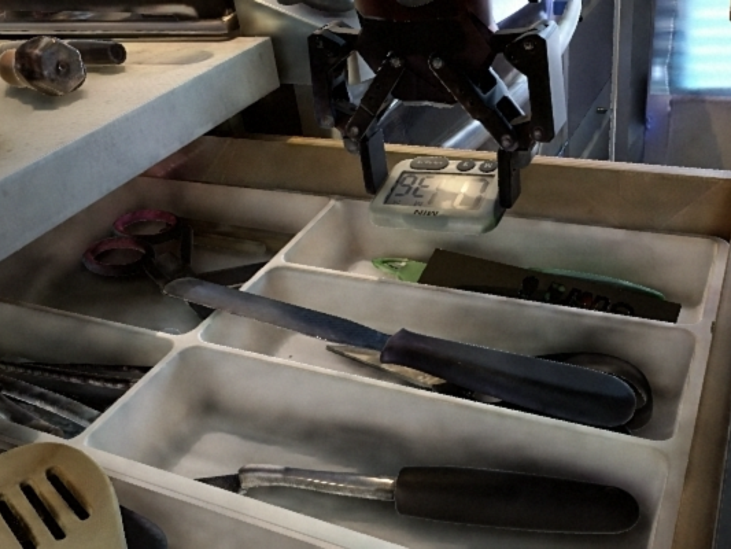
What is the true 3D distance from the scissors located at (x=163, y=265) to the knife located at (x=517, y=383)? 12.7 inches.
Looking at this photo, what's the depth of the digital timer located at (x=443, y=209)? 17.7 inches.
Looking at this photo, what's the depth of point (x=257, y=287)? 19.5 inches.
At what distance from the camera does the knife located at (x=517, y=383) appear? 15.3 inches.
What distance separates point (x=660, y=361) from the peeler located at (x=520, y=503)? 4.9 inches.
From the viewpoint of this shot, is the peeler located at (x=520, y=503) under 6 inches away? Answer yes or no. No.
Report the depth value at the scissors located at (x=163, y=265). 23.5 inches.
